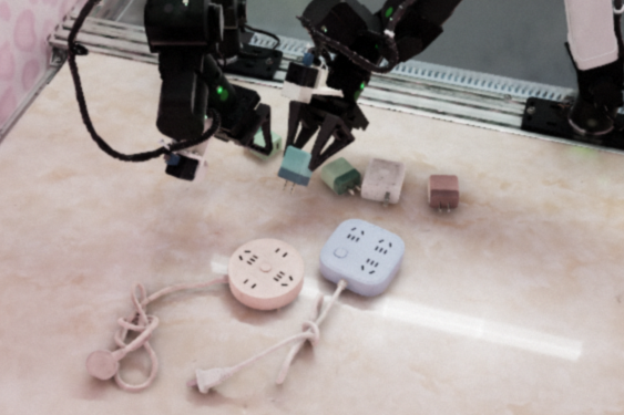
Q1. Tell me the width of the blue square power strip at 370,252 in the real world.
A1. About 103 millimetres

Q2. please estimate depth for the white power cord plug at 211,375
A2. About 993 millimetres

Q3. For a two-finger grasp, how wide is the pink plug at 446,187?
A3. About 41 millimetres

Q4. will need to grip the pink round power strip at 275,287, how wide is it
A4. About 104 millimetres

Q5. For my lab report, what is the width of the white plug at 389,173?
A5. About 55 millimetres

